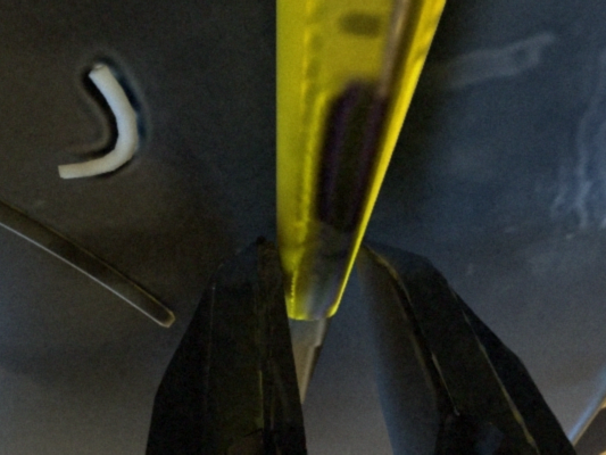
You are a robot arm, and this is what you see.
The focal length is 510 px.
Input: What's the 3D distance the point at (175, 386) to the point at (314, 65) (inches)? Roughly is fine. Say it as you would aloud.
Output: Two inches.
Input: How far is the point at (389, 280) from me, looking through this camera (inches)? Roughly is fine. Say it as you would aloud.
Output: Three inches.
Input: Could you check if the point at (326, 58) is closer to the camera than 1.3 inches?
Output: No.
